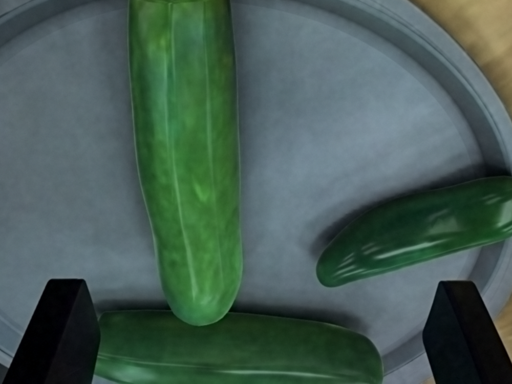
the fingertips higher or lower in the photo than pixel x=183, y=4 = lower
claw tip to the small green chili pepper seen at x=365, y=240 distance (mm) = 126
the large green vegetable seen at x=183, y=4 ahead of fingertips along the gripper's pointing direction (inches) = 2.6
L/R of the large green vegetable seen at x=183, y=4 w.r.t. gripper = left
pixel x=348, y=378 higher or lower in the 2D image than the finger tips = lower
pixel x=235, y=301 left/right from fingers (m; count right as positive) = -0.015
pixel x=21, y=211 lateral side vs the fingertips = left
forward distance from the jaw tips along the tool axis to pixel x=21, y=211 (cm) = 10.4
